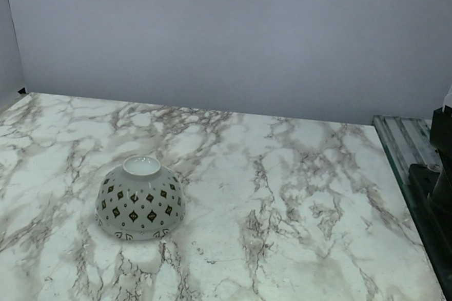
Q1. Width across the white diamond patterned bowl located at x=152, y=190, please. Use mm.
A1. 105

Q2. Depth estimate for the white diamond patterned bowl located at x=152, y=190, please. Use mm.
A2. 482

